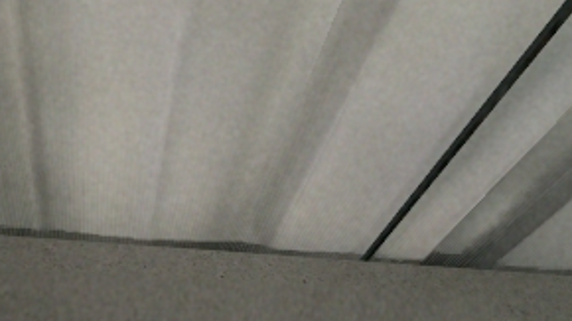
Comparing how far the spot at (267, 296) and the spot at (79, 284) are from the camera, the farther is the spot at (267, 296).
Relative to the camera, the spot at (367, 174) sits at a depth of 44 cm.
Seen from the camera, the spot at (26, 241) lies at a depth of 37 cm.
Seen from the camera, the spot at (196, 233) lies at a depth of 48 cm.
